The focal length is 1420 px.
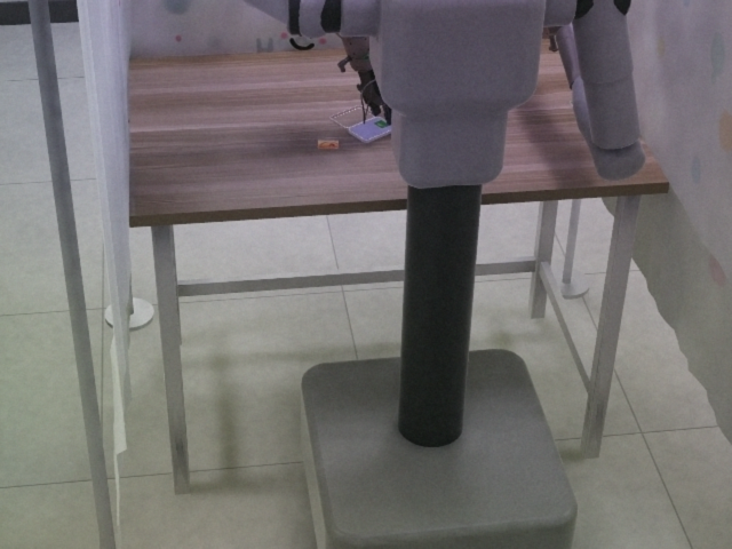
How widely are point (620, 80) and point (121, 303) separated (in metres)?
0.89

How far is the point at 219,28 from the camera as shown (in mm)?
2991

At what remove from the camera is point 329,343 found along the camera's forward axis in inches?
134.92

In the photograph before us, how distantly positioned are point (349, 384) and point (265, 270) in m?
0.82

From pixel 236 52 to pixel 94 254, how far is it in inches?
35.42

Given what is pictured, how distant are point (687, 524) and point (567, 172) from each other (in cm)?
82.5

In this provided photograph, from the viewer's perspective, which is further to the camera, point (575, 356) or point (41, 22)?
point (575, 356)

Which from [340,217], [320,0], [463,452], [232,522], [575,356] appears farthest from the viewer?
[340,217]

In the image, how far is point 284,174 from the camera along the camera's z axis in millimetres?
2660

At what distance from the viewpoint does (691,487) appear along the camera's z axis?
3.06 metres

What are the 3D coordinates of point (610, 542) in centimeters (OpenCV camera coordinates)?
(50.3, 55.2, 292.5)

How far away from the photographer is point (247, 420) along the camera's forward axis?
320.2 cm

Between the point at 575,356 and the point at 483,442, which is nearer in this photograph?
the point at 483,442

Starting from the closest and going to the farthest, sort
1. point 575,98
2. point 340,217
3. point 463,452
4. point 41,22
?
point 41,22
point 575,98
point 463,452
point 340,217

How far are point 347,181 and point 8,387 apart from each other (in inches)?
43.34

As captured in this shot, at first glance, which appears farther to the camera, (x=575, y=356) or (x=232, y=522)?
(x=575, y=356)

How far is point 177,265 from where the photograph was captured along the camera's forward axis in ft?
12.04

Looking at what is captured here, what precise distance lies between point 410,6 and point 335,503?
96.7cm

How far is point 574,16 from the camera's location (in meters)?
2.30

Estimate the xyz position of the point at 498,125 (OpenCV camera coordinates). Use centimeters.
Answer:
(21.8, -24.6, 233.9)

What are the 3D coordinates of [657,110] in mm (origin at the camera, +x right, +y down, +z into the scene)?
(554, -313, 2705)

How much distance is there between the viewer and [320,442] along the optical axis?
2.77 metres

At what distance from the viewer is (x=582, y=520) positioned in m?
2.97
